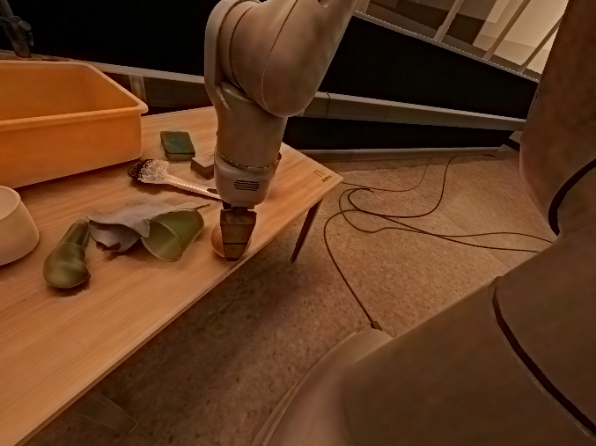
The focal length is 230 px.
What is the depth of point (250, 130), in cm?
24.9
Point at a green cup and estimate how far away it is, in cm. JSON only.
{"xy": [159, 243], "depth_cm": 40.9}
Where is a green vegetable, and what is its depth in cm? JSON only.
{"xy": [56, 269], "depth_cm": 30.7}
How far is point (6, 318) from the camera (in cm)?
28.9
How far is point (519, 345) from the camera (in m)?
0.187
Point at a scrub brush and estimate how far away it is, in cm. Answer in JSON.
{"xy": [156, 172], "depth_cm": 48.8}
